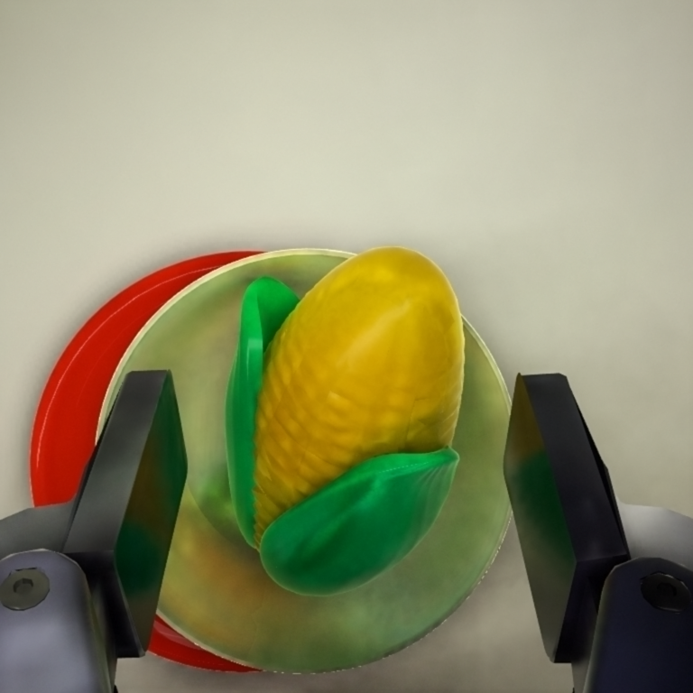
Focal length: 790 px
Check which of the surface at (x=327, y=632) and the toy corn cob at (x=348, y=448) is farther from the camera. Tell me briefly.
Probably the surface at (x=327, y=632).
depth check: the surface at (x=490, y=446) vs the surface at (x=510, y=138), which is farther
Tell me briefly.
The surface at (x=510, y=138) lies farther out.
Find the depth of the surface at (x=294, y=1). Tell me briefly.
Roughly 18.5 centimeters from the viewpoint.
